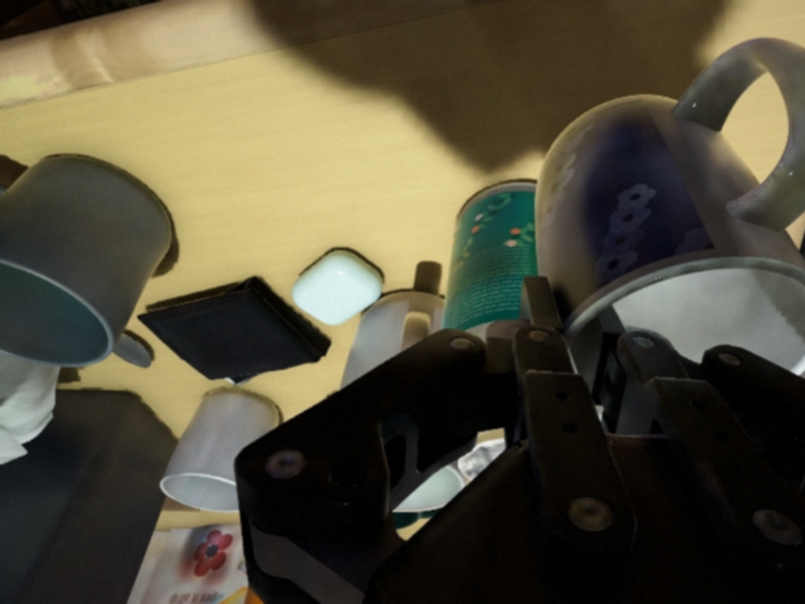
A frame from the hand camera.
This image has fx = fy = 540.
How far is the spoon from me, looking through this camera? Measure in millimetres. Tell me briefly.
About 438 millimetres.
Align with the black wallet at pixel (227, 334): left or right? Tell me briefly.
Pretty sure it's left.
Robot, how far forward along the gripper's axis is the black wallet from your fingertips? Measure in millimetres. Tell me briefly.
Still 198 millimetres.
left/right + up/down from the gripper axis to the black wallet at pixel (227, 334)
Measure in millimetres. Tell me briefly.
It's 205 millimetres to the left and 115 millimetres down.
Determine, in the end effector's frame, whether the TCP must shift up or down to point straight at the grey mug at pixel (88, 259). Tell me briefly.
It's down.
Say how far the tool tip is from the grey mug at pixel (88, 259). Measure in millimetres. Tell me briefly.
My estimate: 245 millimetres.
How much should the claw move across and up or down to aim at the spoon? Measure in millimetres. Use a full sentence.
The move is 308 millimetres to the left and 146 millimetres down.
